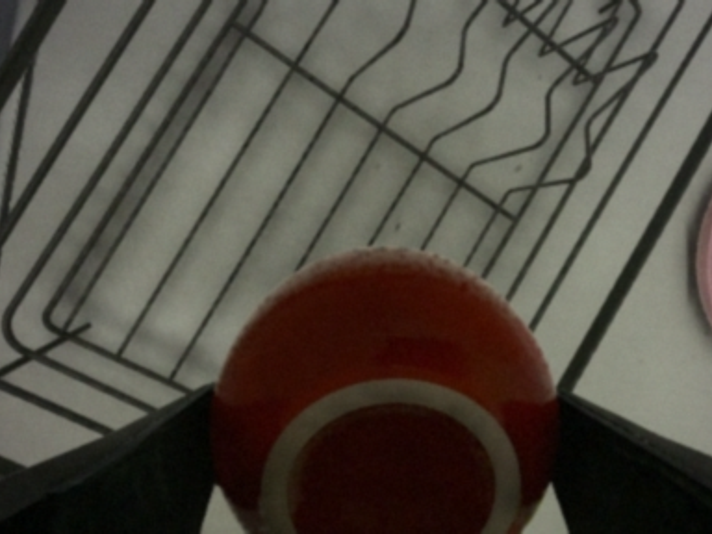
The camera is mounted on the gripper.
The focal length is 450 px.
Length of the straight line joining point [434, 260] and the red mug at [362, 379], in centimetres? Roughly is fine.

~4 cm

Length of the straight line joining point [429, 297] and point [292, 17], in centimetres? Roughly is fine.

~26 cm

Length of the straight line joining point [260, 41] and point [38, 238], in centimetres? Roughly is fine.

~17 cm

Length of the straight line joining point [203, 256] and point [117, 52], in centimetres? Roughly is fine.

~12 cm

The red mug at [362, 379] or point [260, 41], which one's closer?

The red mug at [362, 379] is in front.

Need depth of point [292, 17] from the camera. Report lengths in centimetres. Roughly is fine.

About 28 cm from the camera.

